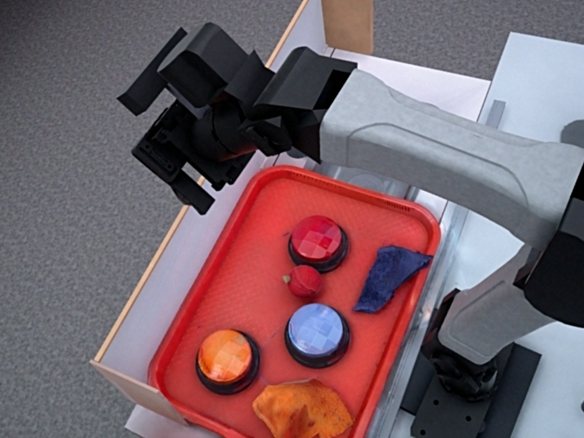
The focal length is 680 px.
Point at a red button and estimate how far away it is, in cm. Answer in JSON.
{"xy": [311, 244], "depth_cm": 95.9}
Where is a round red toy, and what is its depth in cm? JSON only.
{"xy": [304, 284], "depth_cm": 92.0}
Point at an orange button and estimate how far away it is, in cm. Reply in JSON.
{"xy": [230, 366], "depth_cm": 88.0}
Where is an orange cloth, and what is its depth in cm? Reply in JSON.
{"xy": [300, 399], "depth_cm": 85.6}
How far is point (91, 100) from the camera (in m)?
2.308
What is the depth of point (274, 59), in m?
1.029
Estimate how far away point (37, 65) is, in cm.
245.5
